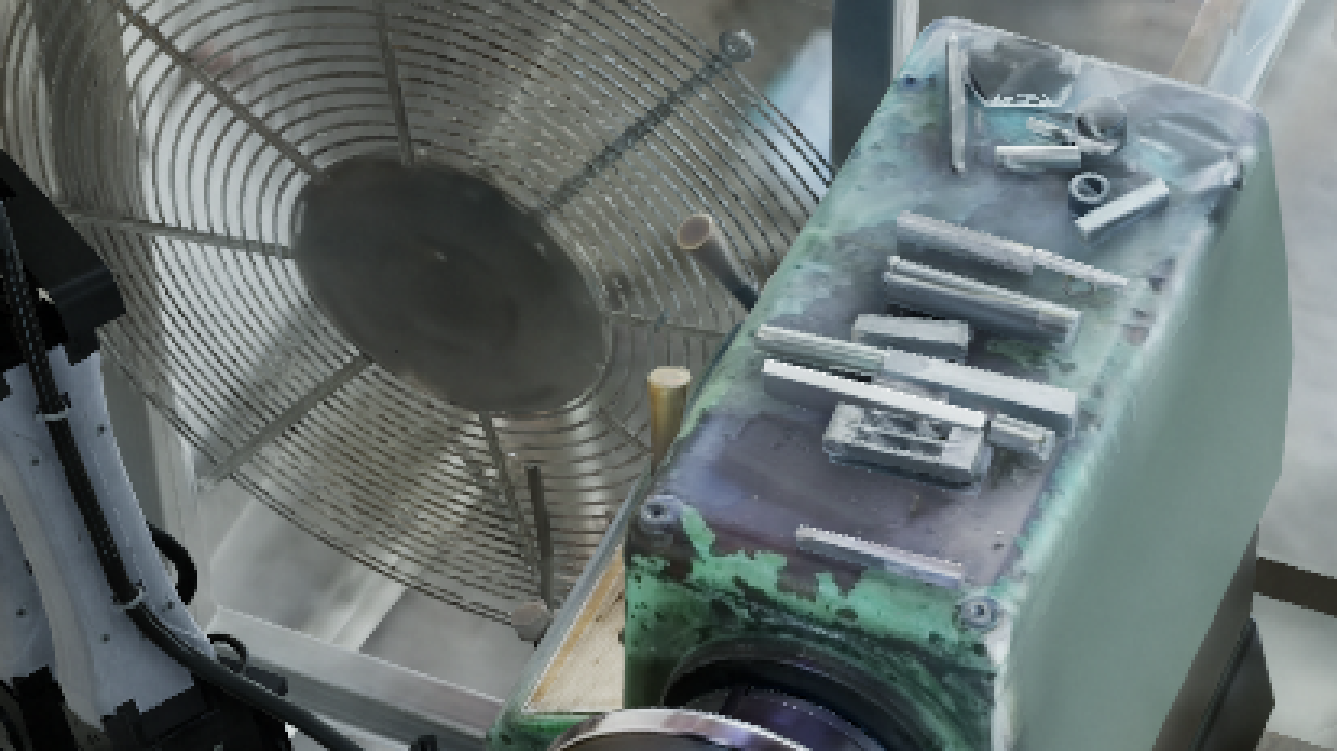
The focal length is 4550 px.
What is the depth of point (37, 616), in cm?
213.6
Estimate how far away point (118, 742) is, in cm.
205.0
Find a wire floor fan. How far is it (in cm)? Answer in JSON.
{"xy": [471, 292], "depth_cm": 291.6}
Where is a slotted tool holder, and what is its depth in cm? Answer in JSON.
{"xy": [917, 445], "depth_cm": 203.7}
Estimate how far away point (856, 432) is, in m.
2.04
